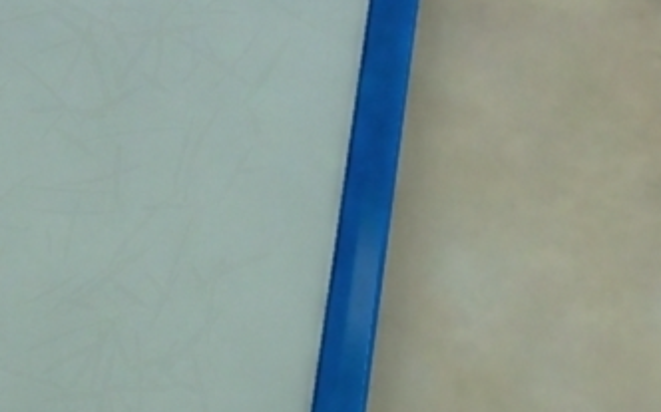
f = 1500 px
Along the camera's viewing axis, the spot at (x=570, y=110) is 183 millimeters out.
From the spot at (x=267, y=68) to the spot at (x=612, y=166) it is 42 millimeters.
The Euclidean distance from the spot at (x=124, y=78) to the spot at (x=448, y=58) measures 40 millimeters.
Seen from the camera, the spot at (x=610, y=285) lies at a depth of 174 millimeters.
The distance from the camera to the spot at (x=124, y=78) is 176 millimeters.
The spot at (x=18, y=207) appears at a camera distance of 169 millimeters.
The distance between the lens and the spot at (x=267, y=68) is 178 millimeters.
